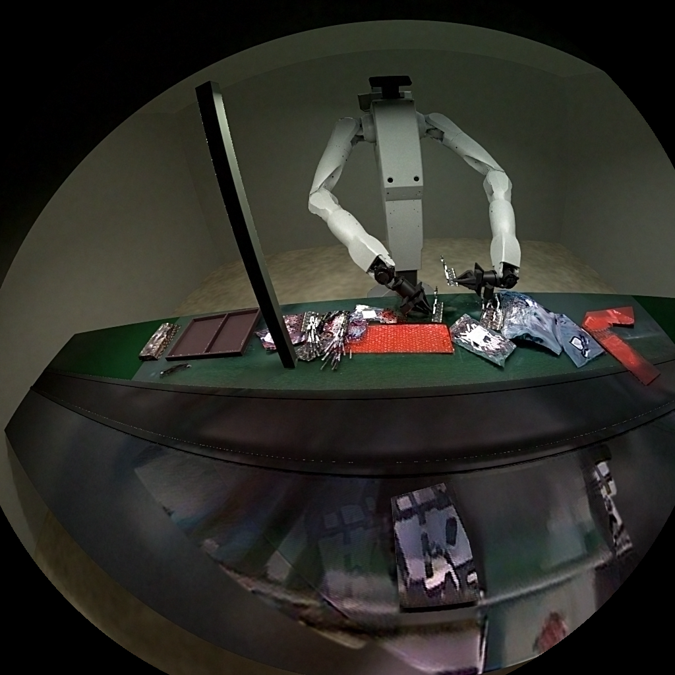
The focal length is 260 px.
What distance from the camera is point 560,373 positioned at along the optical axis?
59.3 centimetres

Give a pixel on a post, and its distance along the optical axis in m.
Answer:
(228, 180), 0.461 m

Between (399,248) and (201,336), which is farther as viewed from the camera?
(399,248)

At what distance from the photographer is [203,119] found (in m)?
0.363

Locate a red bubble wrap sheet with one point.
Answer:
(434,333)

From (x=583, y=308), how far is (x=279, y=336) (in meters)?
1.277

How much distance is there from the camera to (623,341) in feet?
1.892

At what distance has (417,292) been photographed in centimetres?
83.1

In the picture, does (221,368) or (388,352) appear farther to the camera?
(221,368)

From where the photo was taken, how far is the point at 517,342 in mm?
731

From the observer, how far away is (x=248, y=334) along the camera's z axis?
0.969 m

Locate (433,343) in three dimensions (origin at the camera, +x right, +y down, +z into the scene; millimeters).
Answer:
(307, 20, 794)

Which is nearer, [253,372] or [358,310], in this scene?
[253,372]

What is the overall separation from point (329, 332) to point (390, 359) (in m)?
0.252

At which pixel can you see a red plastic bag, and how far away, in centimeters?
(606, 334), 62.7 centimeters

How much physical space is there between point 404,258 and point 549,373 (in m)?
0.917

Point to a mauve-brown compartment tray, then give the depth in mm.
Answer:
(207, 334), 1061 mm

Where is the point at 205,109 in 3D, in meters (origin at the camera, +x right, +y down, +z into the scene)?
(-0.280, -0.483, 0.346)

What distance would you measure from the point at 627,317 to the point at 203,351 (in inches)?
75.01

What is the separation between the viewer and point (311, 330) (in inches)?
35.86

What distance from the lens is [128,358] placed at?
41.43 inches
